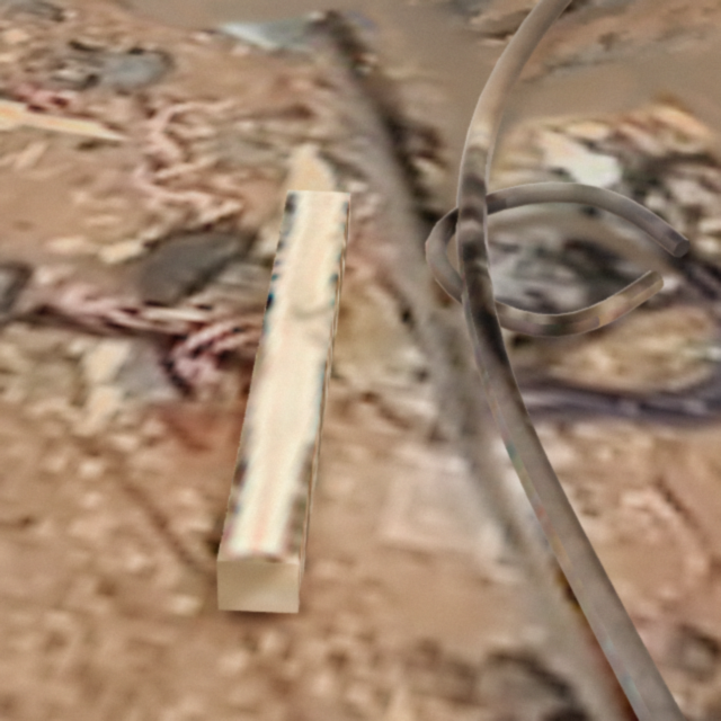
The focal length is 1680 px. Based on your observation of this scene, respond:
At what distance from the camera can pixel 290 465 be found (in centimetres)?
32.7

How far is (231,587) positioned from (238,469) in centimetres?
2.6

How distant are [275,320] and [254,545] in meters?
0.07

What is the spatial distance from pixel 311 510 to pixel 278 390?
0.03m

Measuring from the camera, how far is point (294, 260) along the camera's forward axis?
38.1 cm

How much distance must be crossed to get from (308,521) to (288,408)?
1.03 inches

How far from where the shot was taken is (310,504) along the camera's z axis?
1.080ft

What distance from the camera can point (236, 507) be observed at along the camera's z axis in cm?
31.7

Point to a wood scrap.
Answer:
(267,487)

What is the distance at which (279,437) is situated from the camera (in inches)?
13.11

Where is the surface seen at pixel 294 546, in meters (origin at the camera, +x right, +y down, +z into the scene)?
(-0.012, 0.034, 0.309)

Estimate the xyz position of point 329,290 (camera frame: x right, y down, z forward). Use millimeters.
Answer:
(-7, -16, 372)

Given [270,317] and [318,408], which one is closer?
[318,408]

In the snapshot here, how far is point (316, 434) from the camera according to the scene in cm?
33.5

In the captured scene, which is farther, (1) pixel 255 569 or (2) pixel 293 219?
(2) pixel 293 219

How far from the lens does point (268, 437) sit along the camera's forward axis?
333 mm

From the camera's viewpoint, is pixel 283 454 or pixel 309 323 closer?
pixel 283 454

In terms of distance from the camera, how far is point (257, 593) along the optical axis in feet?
1.02
